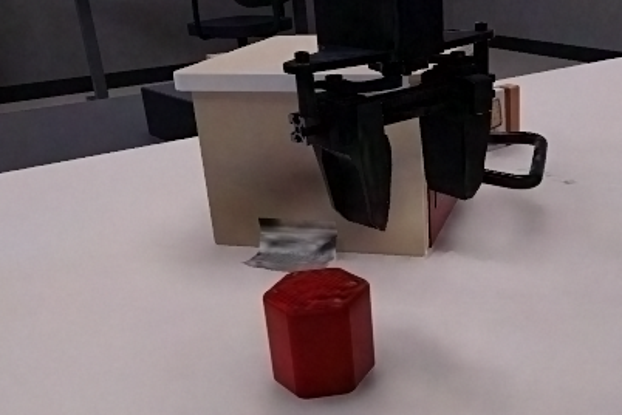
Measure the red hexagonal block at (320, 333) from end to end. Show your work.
True size ≈ 5.4 cm
Endpoints: (313, 269), (328, 396)
Size in pixels = √((328 − 313)² + (396 − 269)²) = 128 px
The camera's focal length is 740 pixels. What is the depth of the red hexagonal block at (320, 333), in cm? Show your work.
Depth = focal length × true size / size in pixels = 740 × 5.4 / 128 = 31.2 cm
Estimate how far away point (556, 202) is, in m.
0.50
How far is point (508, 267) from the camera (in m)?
0.41
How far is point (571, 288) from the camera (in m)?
0.38
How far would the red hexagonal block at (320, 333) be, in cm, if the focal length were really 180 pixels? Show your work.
Depth = focal length × true size / size in pixels = 180 × 5.4 / 128 = 7.6 cm
